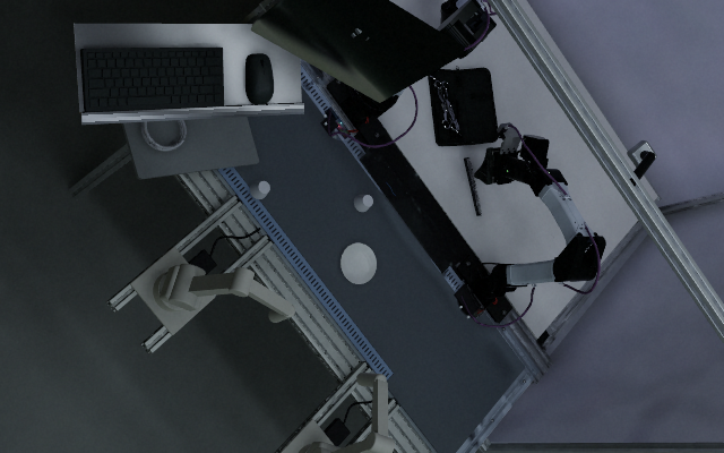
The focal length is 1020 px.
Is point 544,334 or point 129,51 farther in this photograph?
point 544,334

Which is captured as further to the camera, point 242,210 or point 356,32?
point 242,210

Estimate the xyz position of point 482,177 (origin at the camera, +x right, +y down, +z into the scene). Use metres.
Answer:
(0.332, -0.136, 2.807)

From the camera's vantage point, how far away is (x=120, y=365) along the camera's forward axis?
3066 mm

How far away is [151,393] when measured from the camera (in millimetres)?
3099

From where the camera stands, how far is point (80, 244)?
3071 millimetres

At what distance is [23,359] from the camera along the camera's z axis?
292.5cm

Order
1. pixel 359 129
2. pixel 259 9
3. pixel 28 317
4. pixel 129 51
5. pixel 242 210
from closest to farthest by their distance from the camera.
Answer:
pixel 129 51, pixel 259 9, pixel 242 210, pixel 359 129, pixel 28 317

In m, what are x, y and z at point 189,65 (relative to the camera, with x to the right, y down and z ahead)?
(-0.355, -0.332, 2.096)

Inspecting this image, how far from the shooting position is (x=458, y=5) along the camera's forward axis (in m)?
2.655

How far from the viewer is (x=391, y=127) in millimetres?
2798

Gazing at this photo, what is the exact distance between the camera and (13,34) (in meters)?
3.079

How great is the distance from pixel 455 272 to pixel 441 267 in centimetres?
4.6

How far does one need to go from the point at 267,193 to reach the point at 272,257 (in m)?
0.161

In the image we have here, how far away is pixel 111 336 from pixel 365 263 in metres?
0.893

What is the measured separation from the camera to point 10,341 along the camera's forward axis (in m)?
2.917

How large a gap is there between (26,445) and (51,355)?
0.863ft
